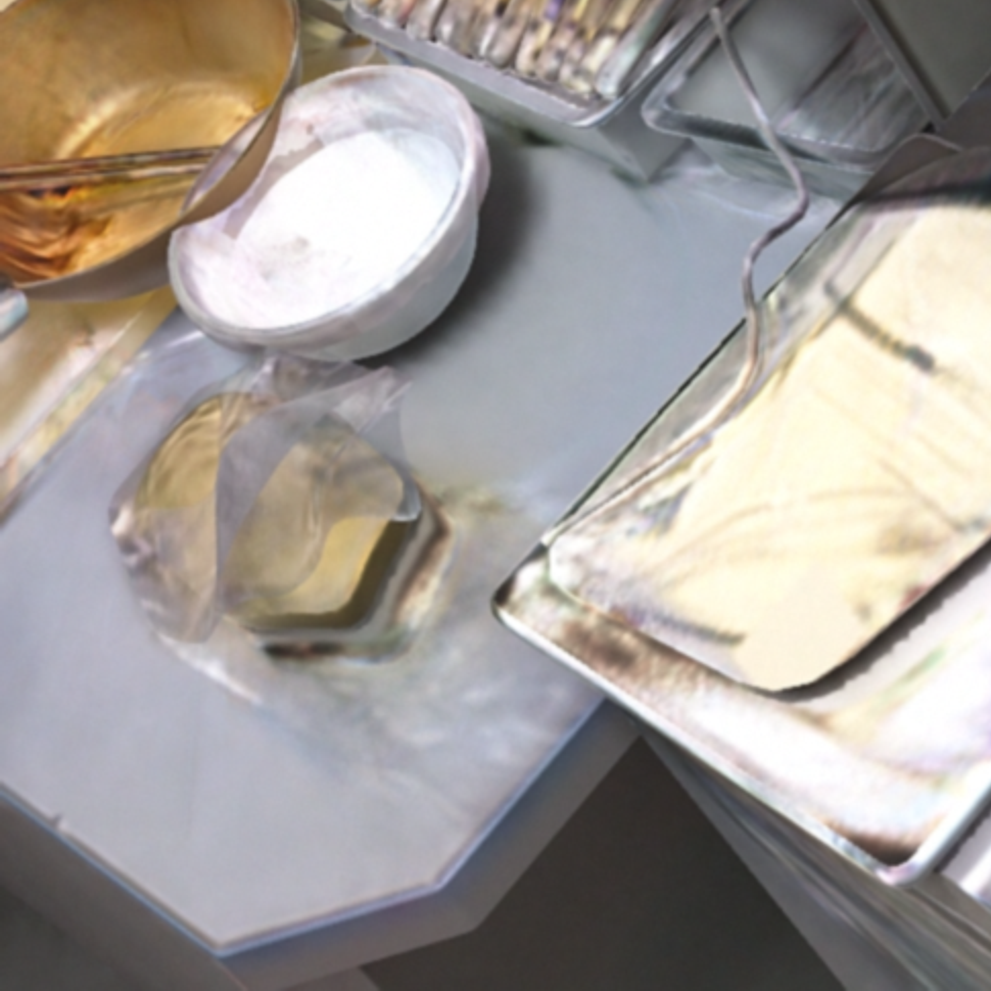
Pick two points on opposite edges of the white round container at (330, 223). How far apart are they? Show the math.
Physical size ≈ 16.6 cm
Endpoints: (227, 349), (447, 82)
Size in pixels = √((447 − 227)² + (349 − 82)²) = 346 px
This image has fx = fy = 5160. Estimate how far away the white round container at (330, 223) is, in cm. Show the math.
Depth = focal length × physical size / size in pixels = 5160 × 16.6 / 346 = 247.6 cm
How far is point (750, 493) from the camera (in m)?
2.12
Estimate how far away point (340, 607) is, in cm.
232.6
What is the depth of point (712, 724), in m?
2.07
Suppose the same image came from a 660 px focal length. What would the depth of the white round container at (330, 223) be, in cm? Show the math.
Depth = focal length × physical size / size in pixels = 660 × 16.6 / 346 = 31.7 cm
